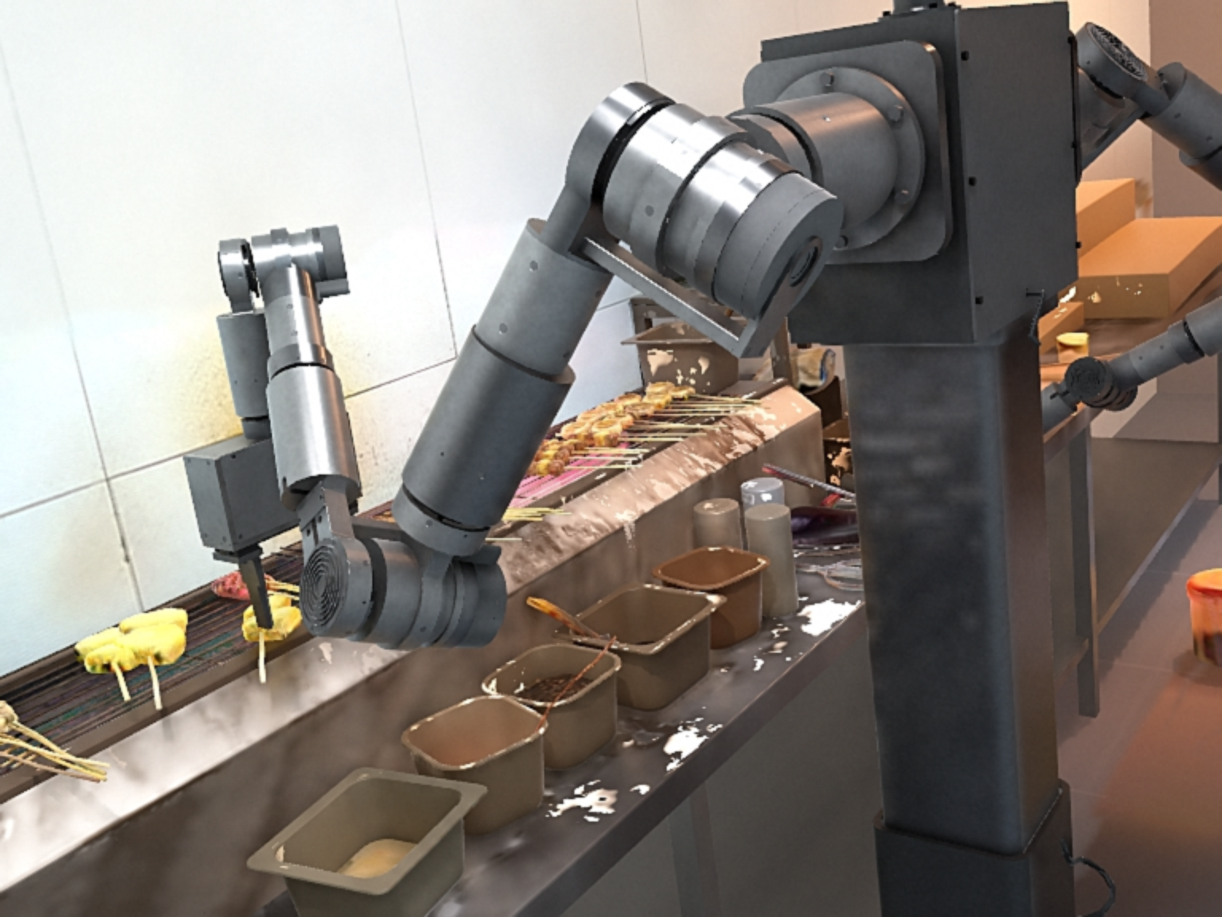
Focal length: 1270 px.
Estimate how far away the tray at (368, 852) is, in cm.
115.9
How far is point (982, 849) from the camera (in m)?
1.230
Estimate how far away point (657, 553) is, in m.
1.715
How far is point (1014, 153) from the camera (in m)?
1.059
